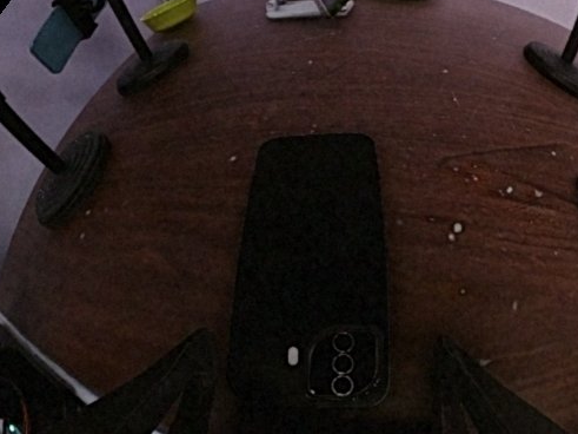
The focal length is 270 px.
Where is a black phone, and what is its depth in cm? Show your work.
Pixel: (301, 297)
Opposite edges: (236, 270), (388, 270)
Size in the image = 388 - 236 = 152 px
True size: about 7.0 cm
Distance from the camera = focal length * true size / size in the image = 270 * 7.0 / 152 = 12.4 cm
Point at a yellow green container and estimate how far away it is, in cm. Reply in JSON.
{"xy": [158, 17], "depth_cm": 28.1}
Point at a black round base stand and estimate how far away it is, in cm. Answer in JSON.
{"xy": [575, 73], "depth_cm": 16.6}
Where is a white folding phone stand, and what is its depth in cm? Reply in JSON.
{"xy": [305, 10], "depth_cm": 25.8}
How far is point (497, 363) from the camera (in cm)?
10.2
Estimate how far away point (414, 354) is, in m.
0.110
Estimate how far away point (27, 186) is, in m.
0.238
